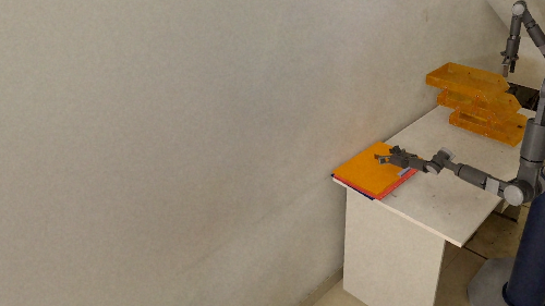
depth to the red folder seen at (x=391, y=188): 1.9 m
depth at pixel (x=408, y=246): 1.9 m
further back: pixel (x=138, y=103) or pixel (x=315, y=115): pixel (x=315, y=115)
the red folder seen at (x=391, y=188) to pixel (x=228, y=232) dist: 0.7 m
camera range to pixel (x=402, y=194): 1.9 m
